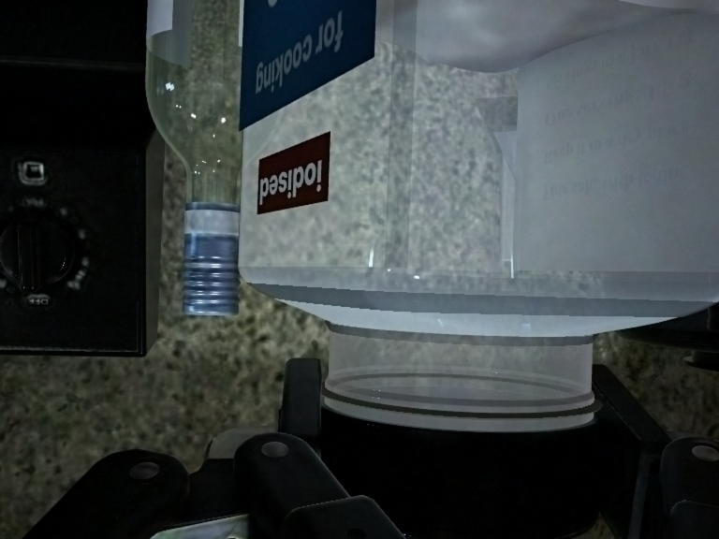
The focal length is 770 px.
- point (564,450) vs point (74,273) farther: point (74,273)
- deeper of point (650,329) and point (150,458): point (650,329)
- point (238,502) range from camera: 11 centimeters
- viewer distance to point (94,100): 54 centimeters
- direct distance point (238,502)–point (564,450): 6 centimeters
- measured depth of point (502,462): 13 centimeters
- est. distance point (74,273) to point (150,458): 43 centimeters
